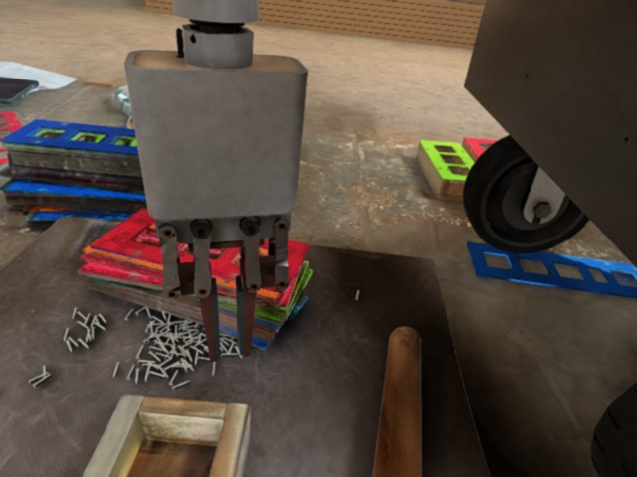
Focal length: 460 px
- the mobile phone located at (1, 95) depth beyond the wooden handled hammer located at (404, 419): 645 mm
- closer to camera (the spot at pixel (555, 31) vs the spot at pixel (181, 77)): the spot at pixel (181, 77)
- camera distance the red frame panel located at (125, 246) minus the spot at pixel (388, 378): 67 mm
